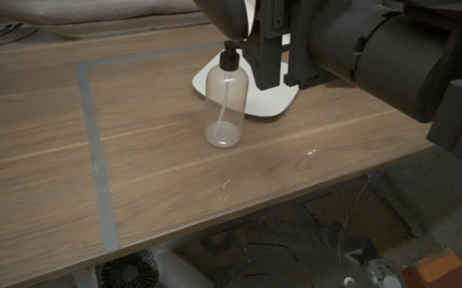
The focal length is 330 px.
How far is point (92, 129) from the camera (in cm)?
60.2
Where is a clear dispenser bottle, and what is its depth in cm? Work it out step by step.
Position in the image: (219, 132)
Opposite edges: (205, 104), (245, 108)
Apparent size = √((245 − 205)² + (108 − 104)²) = 40 px
True size ≈ 6.8 cm
Distance = focal length × true size ÷ apparent size = 330 × 6.8 ÷ 40 = 56.1 cm
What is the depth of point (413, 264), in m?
1.28
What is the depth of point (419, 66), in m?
0.18
